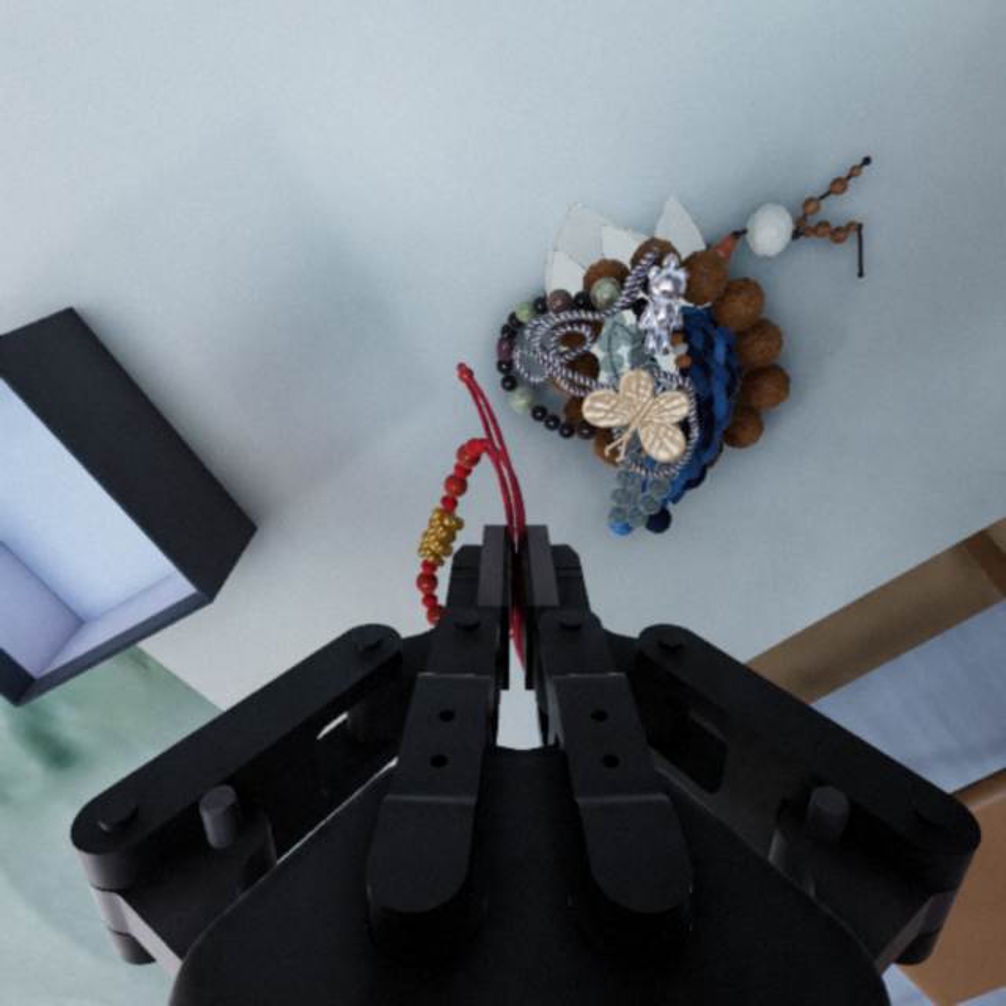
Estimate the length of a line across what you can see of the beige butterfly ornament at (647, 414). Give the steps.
Actual size ≈ 3.7 cm
Endpoints: (583, 414), (686, 414)
Size in the image = 686 − 583 = 103 px
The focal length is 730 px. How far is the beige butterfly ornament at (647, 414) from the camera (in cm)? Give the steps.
Distance from the camera = focal length × actual size ÷ size in the image = 730 × 3.7 ÷ 103 = 26.2 cm
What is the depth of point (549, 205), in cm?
27.1
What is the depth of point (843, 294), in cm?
28.4
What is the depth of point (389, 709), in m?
0.14
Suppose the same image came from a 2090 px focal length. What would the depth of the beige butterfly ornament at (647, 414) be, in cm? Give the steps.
Distance from the camera = focal length × actual size ÷ size in the image = 2090 × 3.7 ÷ 103 = 75.1 cm
